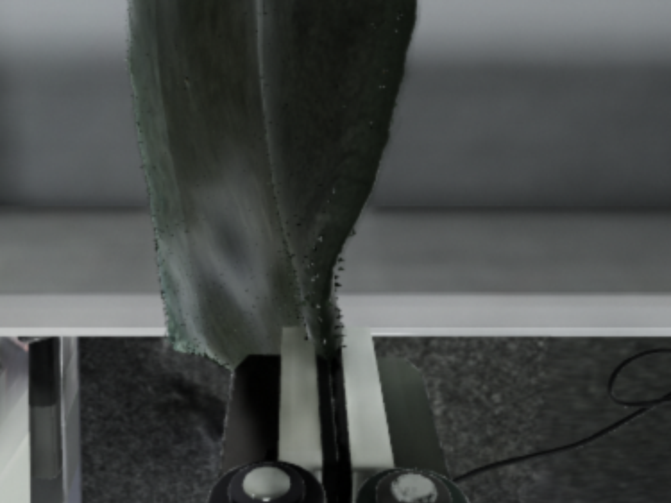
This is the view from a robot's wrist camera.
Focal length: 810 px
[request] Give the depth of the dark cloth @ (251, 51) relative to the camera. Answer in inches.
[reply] The dark cloth @ (251, 51) sits 6.5 in from the camera.
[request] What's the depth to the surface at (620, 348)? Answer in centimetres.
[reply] The distance from the camera to the surface at (620, 348) is 133.6 cm.
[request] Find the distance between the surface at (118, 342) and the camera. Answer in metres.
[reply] In this image, the depth of the surface at (118, 342) is roughly 1.296 m.
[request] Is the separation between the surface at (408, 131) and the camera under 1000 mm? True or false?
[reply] True
